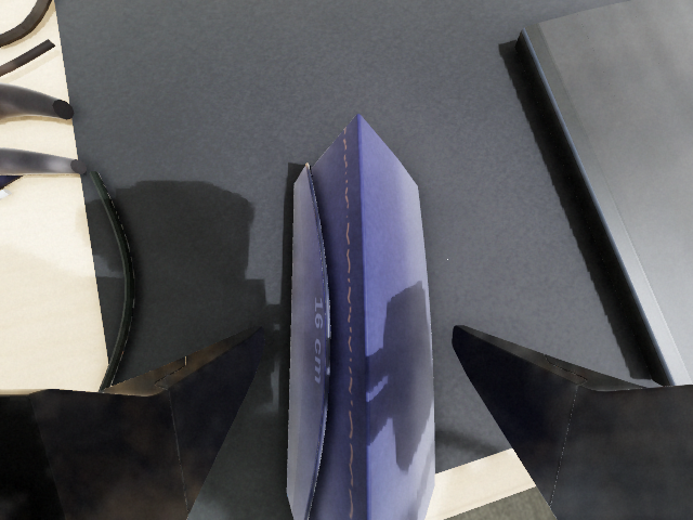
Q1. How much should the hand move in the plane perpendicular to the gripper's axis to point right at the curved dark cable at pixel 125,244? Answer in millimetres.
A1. 126 millimetres to the left, 40 millimetres up

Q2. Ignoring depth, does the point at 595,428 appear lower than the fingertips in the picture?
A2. Yes

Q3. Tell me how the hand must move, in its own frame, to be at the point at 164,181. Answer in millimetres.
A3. 111 millimetres to the left, 74 millimetres up, 45 millimetres forward

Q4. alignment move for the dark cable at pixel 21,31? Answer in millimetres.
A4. 206 millimetres to the left, 167 millimetres up

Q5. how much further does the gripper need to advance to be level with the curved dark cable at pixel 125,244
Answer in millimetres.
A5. About 30 millimetres

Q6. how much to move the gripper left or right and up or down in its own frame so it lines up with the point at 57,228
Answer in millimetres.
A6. 172 millimetres to the left, 48 millimetres up

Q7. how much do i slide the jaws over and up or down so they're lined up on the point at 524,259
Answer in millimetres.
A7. 99 millimetres to the right, 30 millimetres up

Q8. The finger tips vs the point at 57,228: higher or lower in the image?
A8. Lower

